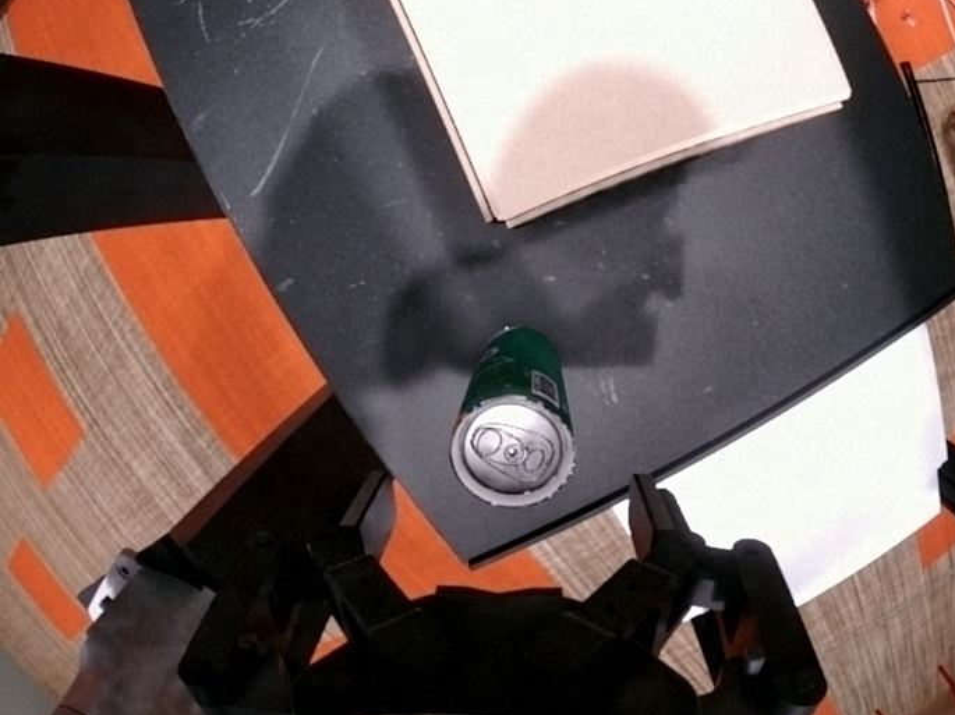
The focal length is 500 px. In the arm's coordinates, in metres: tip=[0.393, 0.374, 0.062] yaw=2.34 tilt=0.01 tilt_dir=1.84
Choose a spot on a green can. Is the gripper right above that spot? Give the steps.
Green can: at (516, 378)
Where the gripper would land: (513, 456)
Gap right in the picture ≈ 0.002 m
Gap up in the picture ≈ 0.028 m
Picture right, in the arm's axes = (cos(yaw), sin(yaw)) = (cos(2.34), sin(2.34)) = (-0.696, 0.718)
Picture up, in the arm's axes = (-sin(yaw), cos(yaw)) = (-0.718, -0.696)
Move = gap right * picture right + gap up * picture up = 0.002 * (-0.696, 0.718) + 0.028 * (-0.718, -0.696) = (-0.021, -0.018) m
Target = tip + move = (0.393, 0.374) + (-0.021, -0.018) = (0.372, 0.356) m
Length of the move = sqrt((-0.021)^2 + (-0.018)^2) = 0.028 m
Lined up (within 0.02 m)? 0.028 >= 0.02, so no
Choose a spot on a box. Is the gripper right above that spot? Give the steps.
Box: at (654, 49)
Where the gripper would land: (513, 456)
Gap right in the picture ≈ 0.061 m
Gap up in the picture ≈ 0.174 m
Picture right, in the arm's axes = (cos(yaw), sin(yaw)) = (cos(2.34), sin(2.34)) = (-0.696, 0.718)
Picture up, in the arm's axes = (-sin(yaw), cos(yaw)) = (-0.718, -0.696)
Move = gap right * picture right + gap up * picture up = 0.061 * (-0.696, 0.718) + 0.174 * (-0.718, -0.696) = (-0.167, -0.077) m
Target = tip + move = (0.393, 0.374) + (-0.167, -0.077) = (0.226, 0.297) m
Length of the move = sqrt((-0.167)^2 + (-0.077)^2) = 0.184 m
Lined up (within 0.02 m)? 0.184 >= 0.02, so no
